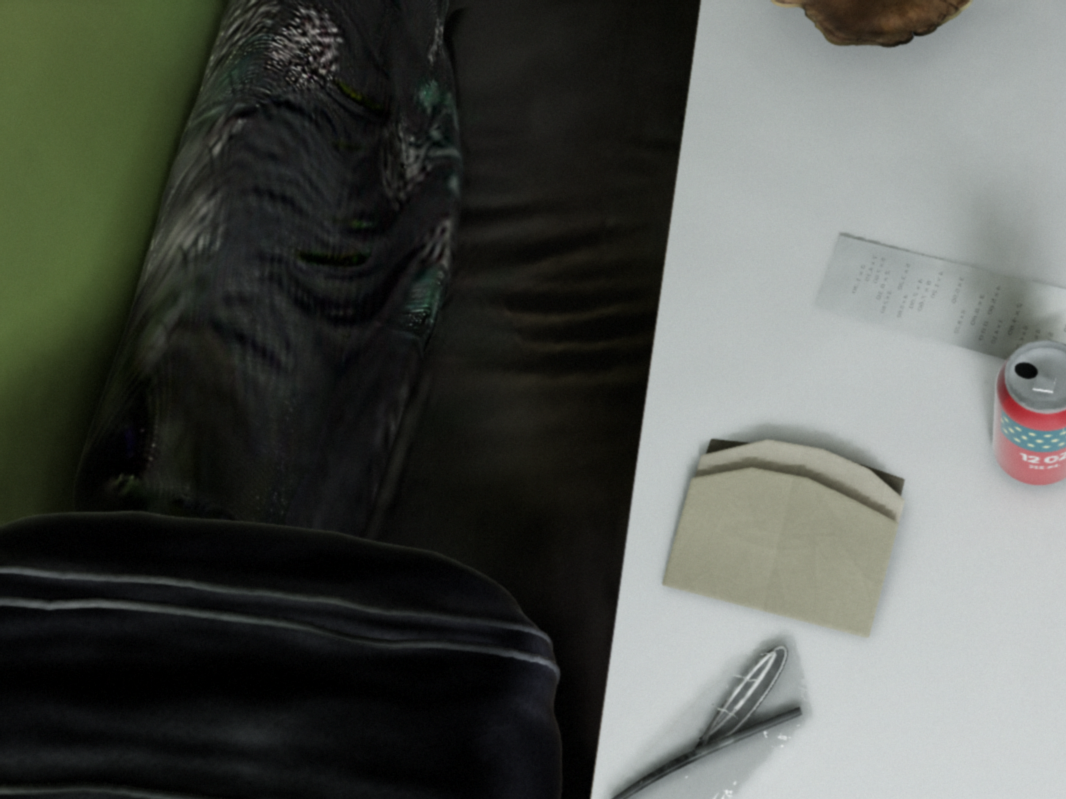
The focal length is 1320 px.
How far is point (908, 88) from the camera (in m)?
1.187
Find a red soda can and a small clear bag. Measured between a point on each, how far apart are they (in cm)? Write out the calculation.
Red soda can: pixel (1051, 435), depth ≈ 90.9 cm
Small clear bag: pixel (725, 729), depth ≈ 95.2 cm
Difference in the image plane ≈ 30.6 cm
Depth difference = 95.2 − 90.9 = 4.3 cm
Straight-line distance = √(difference in the image plane² + depth difference²) = √(30.6² + 4.3²) = 30.9 cm
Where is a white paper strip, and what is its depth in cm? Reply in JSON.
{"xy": [880, 279], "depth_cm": 110.2}
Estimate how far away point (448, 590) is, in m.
1.073
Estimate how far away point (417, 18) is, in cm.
152.7
